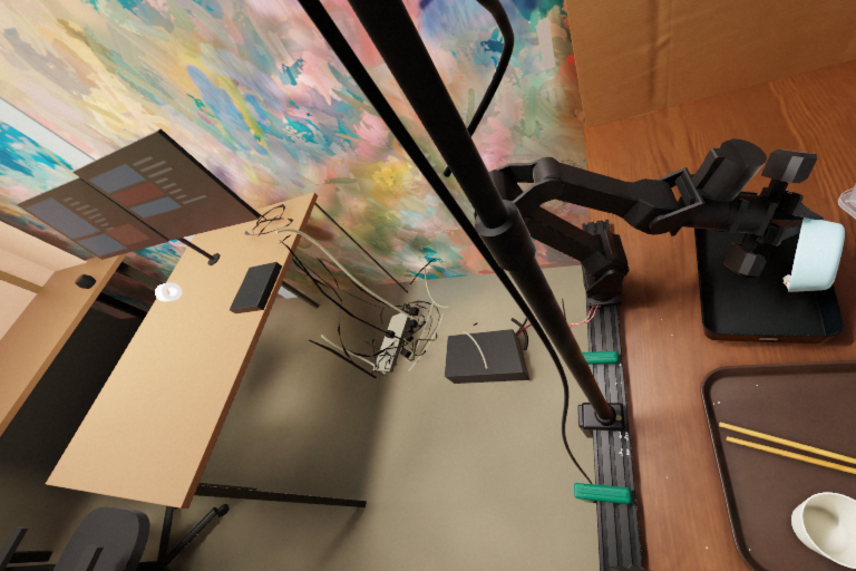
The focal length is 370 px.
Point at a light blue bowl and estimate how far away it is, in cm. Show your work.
Location: (814, 259)
Endpoints: (811, 291), (825, 221)
Size in pixels = sqrt((825 - 811)**2 + (291 - 221)**2) = 71 px
Actual size ~ 10.4 cm
Distance = focal length * actual size / size in pixels = 370 * 10.4 / 71 = 54.2 cm
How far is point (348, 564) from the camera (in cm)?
146.8
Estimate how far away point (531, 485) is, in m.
1.351
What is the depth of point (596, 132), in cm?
104.9
